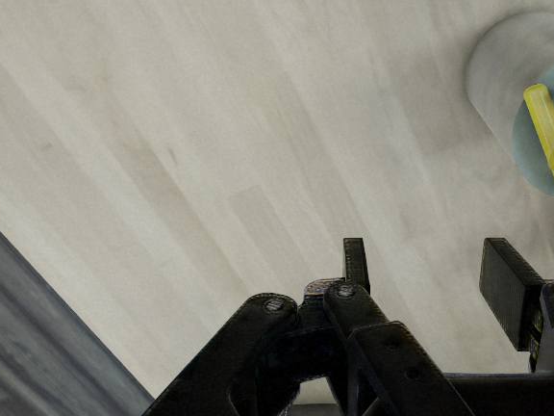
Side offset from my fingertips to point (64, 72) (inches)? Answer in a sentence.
That's 11.4 in to the left.
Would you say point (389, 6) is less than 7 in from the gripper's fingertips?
no
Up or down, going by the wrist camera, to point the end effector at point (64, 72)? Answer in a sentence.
Shift up.
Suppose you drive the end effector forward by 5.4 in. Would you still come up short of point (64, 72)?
yes
